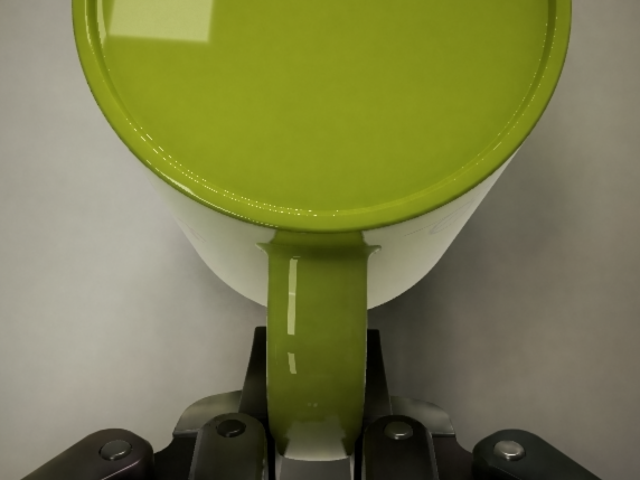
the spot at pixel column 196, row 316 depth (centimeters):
23.1
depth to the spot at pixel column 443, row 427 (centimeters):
14.2
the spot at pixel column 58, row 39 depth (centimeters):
24.5
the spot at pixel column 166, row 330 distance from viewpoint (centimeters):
23.1
